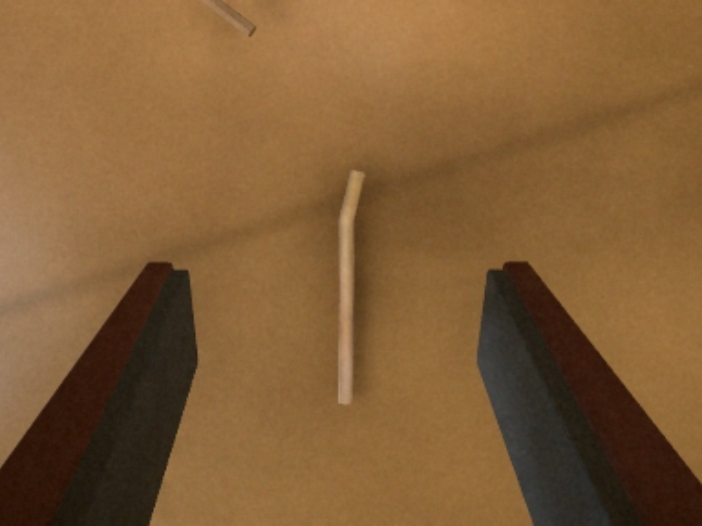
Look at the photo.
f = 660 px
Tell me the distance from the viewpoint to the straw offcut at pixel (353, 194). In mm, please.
Around 144 mm.
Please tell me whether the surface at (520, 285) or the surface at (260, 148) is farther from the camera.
I'd go with the surface at (260, 148).
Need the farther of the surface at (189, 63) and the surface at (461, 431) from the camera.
That would be the surface at (461, 431).
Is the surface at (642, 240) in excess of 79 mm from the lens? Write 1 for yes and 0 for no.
1
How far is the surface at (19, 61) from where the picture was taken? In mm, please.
About 138 mm from the camera.
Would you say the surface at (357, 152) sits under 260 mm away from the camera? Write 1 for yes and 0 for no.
1
